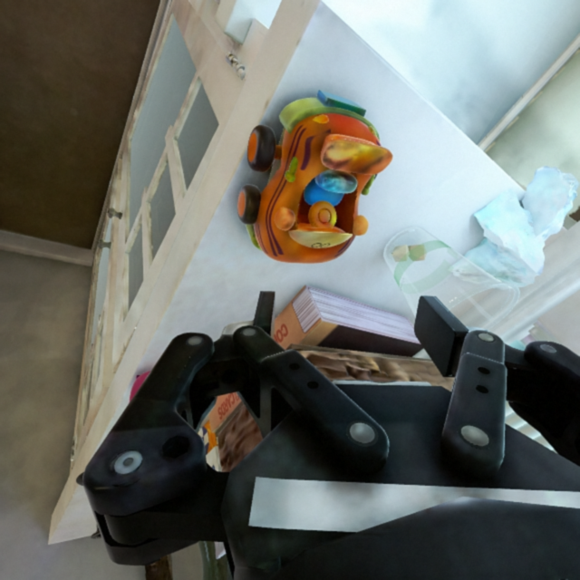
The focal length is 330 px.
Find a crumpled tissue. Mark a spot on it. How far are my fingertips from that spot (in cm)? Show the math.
Where the fingertips would meet: at (343, 304), depth ≈ 17.1 cm
Crumpled tissue: at (546, 203), depth ≈ 35.1 cm
Forward = object depth - fingertip depth = 35.1 - 17.1 = 18.0 cm
Right of the fingertips ≈ 24.6 cm
Down from the fingertips ≈ -10.0 cm
Total distance = sqrt(forward^2 + right^2 + down^2) = sqrt(18.0^2 + 24.6^2 + (-10.0)^2) = 32.1 cm
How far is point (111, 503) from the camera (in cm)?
6.5
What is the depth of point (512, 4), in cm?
41.8
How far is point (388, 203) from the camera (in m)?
0.314
